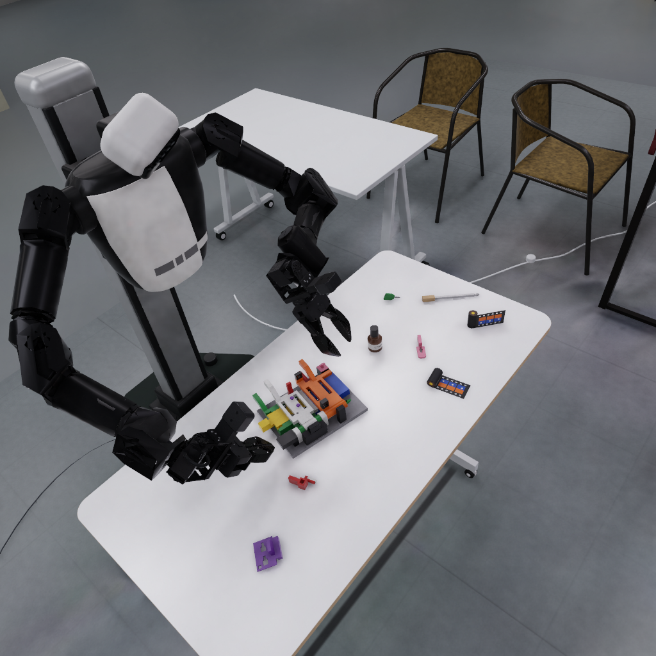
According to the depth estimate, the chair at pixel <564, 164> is 2.79 meters from the camera.
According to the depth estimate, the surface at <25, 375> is 1.00 meters from the camera.
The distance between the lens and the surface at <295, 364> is 1.52 meters.
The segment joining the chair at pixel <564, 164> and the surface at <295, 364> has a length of 2.02 meters.
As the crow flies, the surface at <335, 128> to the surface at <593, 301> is 1.50 meters.
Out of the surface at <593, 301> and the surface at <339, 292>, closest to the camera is the surface at <339, 292>.
